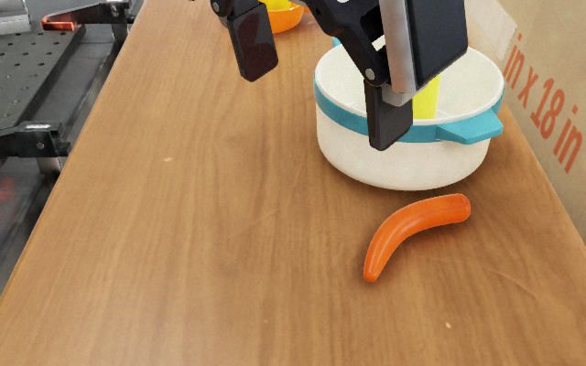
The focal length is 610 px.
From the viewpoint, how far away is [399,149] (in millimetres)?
367

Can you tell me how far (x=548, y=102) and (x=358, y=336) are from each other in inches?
10.82

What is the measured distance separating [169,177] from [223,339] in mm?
142

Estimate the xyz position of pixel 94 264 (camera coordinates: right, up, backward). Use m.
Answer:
(-0.112, -0.046, -0.346)

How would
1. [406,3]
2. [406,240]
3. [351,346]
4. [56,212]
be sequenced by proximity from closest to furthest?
[406,3]
[351,346]
[406,240]
[56,212]

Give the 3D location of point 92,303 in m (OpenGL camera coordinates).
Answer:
(-0.106, -0.063, -0.323)

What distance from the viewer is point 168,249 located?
35.4 cm

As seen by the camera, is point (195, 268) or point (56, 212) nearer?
point (195, 268)

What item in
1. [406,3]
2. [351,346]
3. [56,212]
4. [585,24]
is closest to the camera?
[406,3]

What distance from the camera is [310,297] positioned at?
323 mm

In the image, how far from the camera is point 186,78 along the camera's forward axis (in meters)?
0.520

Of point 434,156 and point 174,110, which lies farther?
point 174,110

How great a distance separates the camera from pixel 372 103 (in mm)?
248

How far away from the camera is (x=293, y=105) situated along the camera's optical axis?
480 millimetres

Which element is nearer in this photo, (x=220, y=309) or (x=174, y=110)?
(x=220, y=309)

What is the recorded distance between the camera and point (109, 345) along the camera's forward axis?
11.86 inches

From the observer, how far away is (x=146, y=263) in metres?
0.345

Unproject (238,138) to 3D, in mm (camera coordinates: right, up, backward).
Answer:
(-40, 32, -445)

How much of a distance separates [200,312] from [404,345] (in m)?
0.104

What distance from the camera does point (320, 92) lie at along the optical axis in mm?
386

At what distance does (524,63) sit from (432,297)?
0.280 m

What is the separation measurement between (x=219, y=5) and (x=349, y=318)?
0.549 ft
